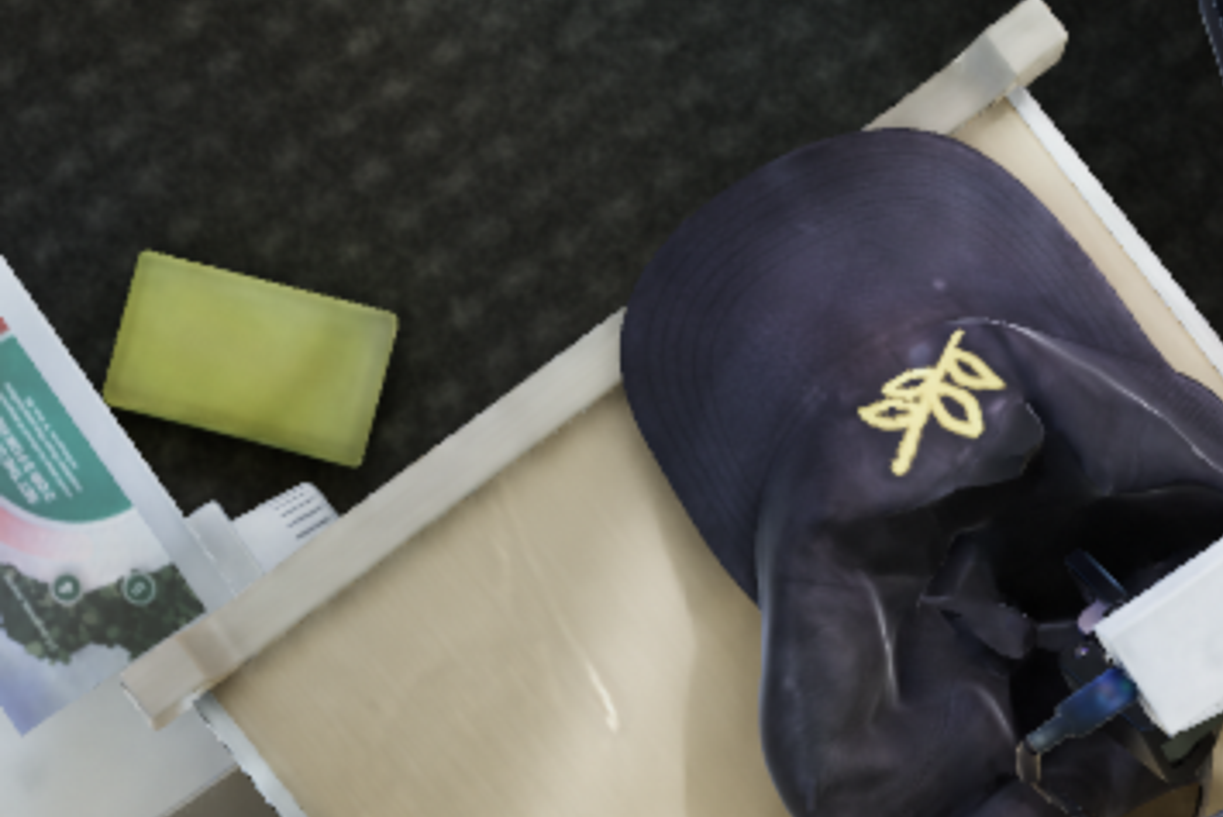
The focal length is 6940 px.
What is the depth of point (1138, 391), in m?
2.322
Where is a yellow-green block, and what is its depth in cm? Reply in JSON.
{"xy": [297, 380], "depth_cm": 299.6}
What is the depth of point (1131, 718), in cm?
222.8
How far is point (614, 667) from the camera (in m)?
2.323
